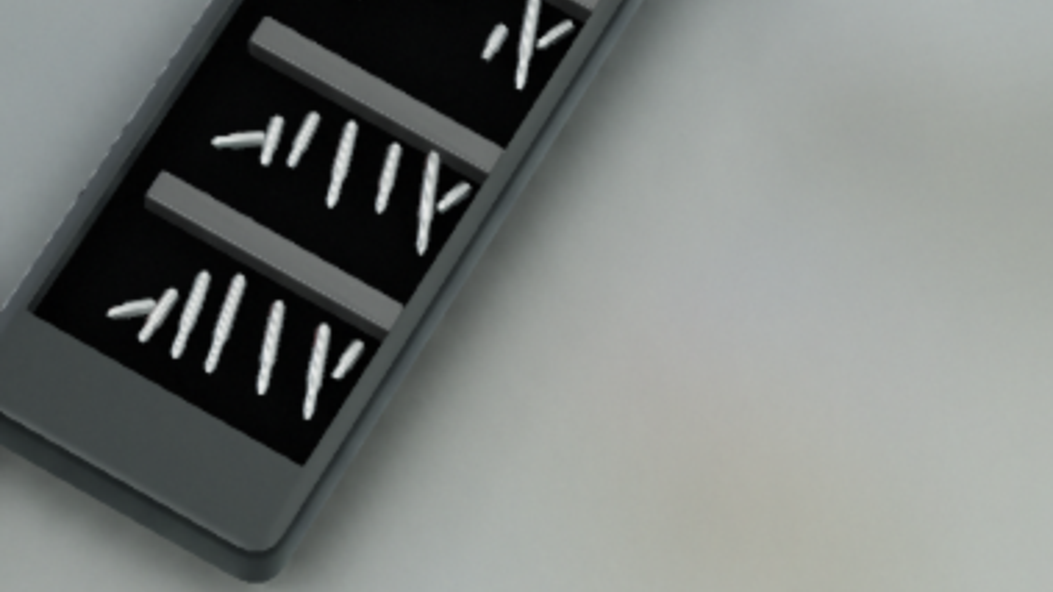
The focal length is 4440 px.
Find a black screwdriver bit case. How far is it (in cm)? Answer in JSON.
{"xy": [254, 162], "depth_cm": 69.6}
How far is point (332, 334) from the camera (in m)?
0.689
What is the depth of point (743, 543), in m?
0.700
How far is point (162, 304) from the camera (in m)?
0.682
